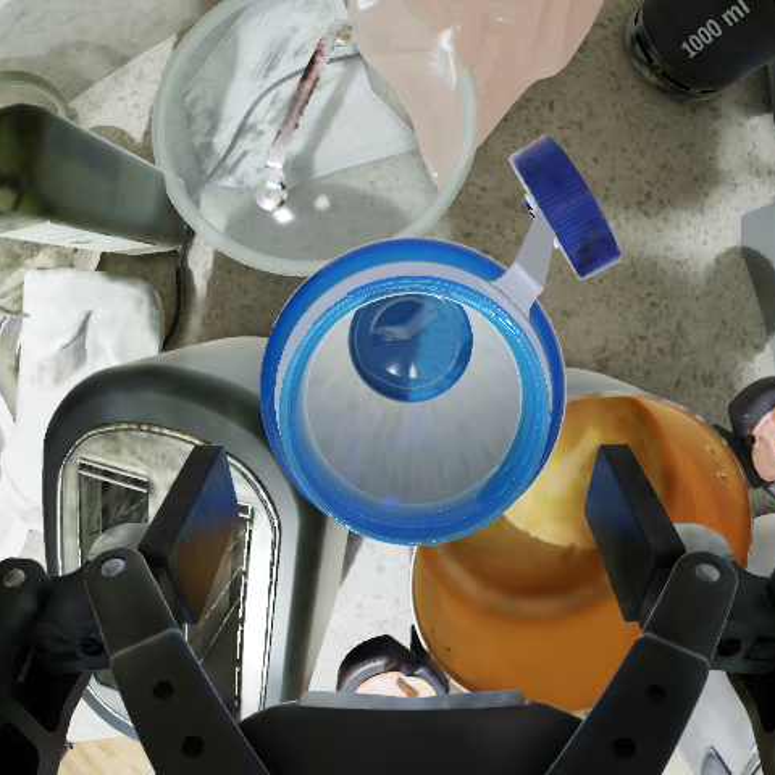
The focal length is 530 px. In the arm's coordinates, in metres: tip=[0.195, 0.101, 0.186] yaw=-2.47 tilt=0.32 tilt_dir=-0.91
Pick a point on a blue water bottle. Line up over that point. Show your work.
Blue water bottle: pixel (397, 409)
Where the gripper would land: (409, 354)
Offset right in the picture ≈ -0.007 m
Offset up in the picture ≈ -0.035 m
Picture right, in the arm's axes = (cos(yaw), sin(yaw)) = (cos(-2.47), sin(-2.47)) = (-0.783, -0.622)
Picture up, in the arm's axes = (-sin(yaw), cos(yaw)) = (0.622, -0.783)
Move = offset right × picture right + offset up × picture up = -0.007 × (-0.783, -0.622) + (-0.035) × (0.622, -0.783) = (-0.016, 0.032) m
Target = tip + move = (0.195, 0.101) + (-0.016, 0.032) = (0.179, 0.133) m
Length of the move = √((-0.016)² + 0.032²) = 0.036 m
Lined up before the move (within 0.02 m)? 0.036 ≥ 0.02, so no
